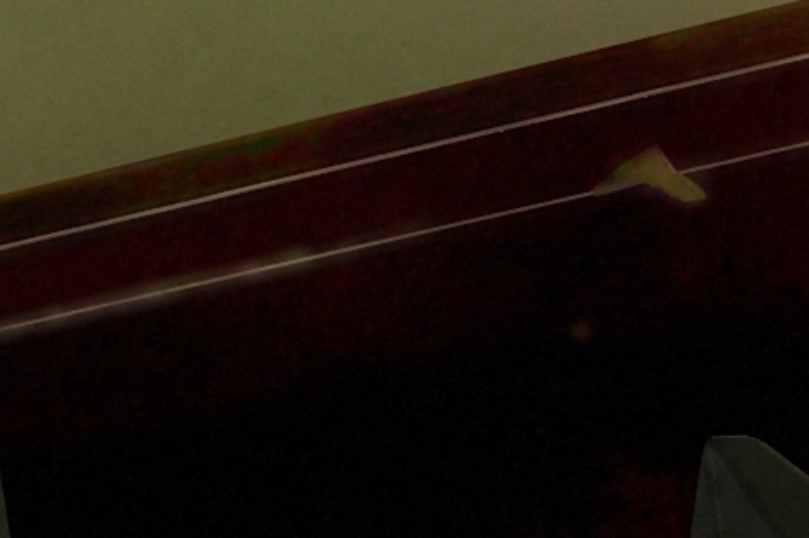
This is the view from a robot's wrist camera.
How far do I need to slide sideways to line up with the surface at 676,190 (mm)? Number only. Count right as positive.
+95
The surface at 632,183: still ahead of the fingertips after they advance 200 mm in the direction they face?
Yes.
How far should I advance the hand so its fingertips are level with the bent olive scrap at 653,158 (mm)? Number only.
340
For the bent olive scrap at 653,158, what's the left/right correction for the gripper (mm)? Number only. Use signs: + is right.
+87
Which direction, left or right, aligns the end effector with the surface at 632,183?
right
